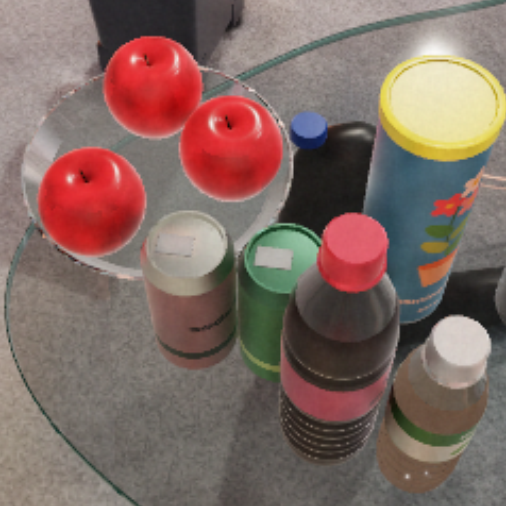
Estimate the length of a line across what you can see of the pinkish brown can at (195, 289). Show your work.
Physical size ~ 5.4 cm
Opposite edges: (147, 291), (235, 288)
Size in pixels = sqrt((235 - 147)**2 + (291 - 288)**2) = 88 px
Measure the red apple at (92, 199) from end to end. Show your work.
Physical size ~ 7.7 cm
Opposite edges: (92, 146), (92, 256)
Size in pixels = 256 - 146 = 110 px
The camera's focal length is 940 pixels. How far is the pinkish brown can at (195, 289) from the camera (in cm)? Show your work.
Distance = focal length * physical size / size in pixels = 940 * 5.4 / 88 = 57.7 cm
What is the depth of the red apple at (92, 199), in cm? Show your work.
Distance = focal length * physical size / size in pixels = 940 * 7.7 / 110 = 65.8 cm
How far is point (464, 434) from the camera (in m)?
0.506
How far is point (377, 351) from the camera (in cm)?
47.1
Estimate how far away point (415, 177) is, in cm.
51.8
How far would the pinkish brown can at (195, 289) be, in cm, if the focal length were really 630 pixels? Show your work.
Distance = focal length * physical size / size in pixels = 630 * 5.4 / 88 = 38.7 cm
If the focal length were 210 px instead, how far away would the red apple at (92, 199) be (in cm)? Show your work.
Distance = focal length * physical size / size in pixels = 210 * 7.7 / 110 = 14.7 cm
